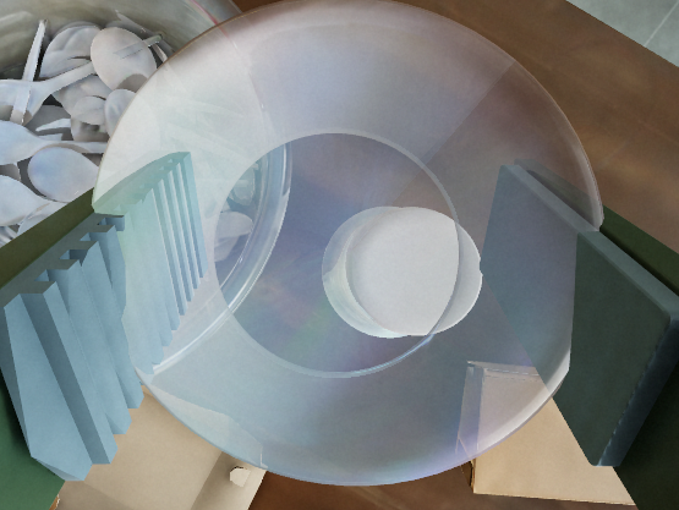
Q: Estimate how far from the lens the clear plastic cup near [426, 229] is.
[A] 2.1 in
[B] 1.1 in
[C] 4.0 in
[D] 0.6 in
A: [A] 2.1 in
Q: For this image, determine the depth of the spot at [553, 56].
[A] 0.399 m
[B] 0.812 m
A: [A] 0.399 m
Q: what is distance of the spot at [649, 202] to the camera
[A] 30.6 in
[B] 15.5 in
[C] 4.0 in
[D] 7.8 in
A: [B] 15.5 in
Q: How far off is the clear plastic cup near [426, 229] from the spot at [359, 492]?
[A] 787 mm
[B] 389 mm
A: [B] 389 mm
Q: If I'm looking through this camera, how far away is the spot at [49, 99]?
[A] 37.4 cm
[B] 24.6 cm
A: [A] 37.4 cm
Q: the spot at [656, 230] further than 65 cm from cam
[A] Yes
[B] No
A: [B] No
